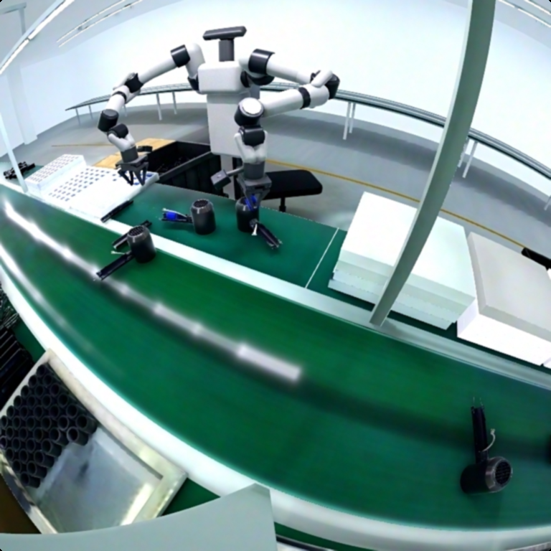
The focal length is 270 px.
- So which is further, the spot at pixel (112,387) or the white tray at (50,199)? Tell me briefly.
- The white tray at (50,199), I'd say.
- How far is the spot at pixel (500,442) from me, looking through this camera? Tell me briefly.
- 38.2 cm or so.
- How far is it from the white tray at (50,199) over to the black hollow cylinders at (26,437)? Tell me briefly.
- About 121.3 cm apart.
- What is the Euclidean distance between the spot at pixel (209,69) and the spot at pixel (500,442)? Tell me briefly.
- I get 144.1 cm.
